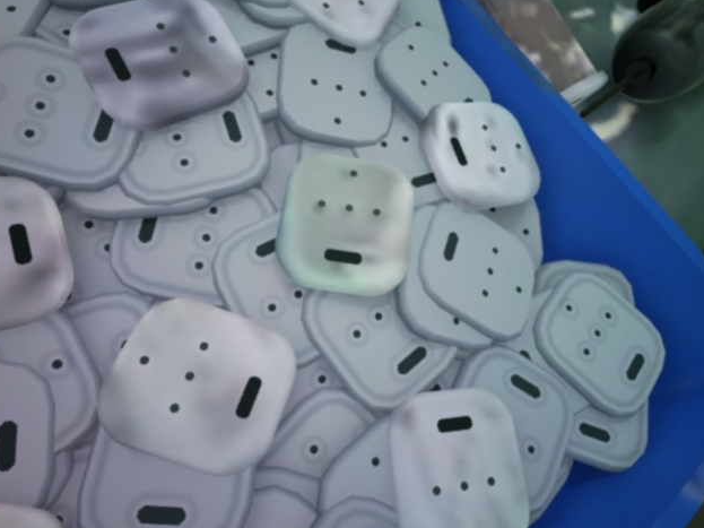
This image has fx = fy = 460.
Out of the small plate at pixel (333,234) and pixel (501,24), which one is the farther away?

Pixel (501,24)

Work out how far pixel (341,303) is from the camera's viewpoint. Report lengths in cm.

10.7 centimeters

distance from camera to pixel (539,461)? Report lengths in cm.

11.0 centimeters

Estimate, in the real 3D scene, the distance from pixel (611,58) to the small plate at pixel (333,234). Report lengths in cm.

17.1 centimeters

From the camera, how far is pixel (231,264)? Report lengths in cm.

10.6 centimeters

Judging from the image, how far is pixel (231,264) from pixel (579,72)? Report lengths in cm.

13.3 centimeters

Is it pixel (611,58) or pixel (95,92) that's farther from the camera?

Pixel (611,58)

